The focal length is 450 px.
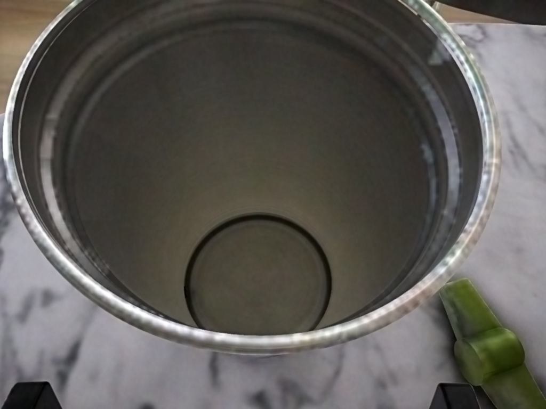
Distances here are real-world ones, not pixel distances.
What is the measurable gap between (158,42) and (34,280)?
13.6 cm

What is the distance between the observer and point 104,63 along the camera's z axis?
0.113m

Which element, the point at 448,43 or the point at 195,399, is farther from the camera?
the point at 195,399

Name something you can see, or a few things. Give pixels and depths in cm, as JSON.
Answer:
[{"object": "silver cup", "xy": [287, 169], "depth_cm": 17.9}]

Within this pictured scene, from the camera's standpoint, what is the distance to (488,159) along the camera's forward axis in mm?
82

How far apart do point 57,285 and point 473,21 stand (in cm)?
143.3

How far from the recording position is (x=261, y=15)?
12.5 centimetres

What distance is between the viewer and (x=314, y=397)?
0.587 feet

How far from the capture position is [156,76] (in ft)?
0.423

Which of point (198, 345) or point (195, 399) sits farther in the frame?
point (195, 399)

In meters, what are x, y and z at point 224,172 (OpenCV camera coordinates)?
(-0.020, -0.013, 0.181)

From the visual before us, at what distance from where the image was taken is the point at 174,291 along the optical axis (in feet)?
0.578

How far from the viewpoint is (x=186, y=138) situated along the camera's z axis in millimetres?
155

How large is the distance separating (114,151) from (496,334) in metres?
0.156

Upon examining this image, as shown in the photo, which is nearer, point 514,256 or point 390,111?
point 390,111

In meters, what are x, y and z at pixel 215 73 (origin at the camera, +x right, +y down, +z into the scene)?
(-0.018, -0.041, 0.139)

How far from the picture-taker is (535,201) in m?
0.217

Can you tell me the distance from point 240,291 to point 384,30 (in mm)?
122
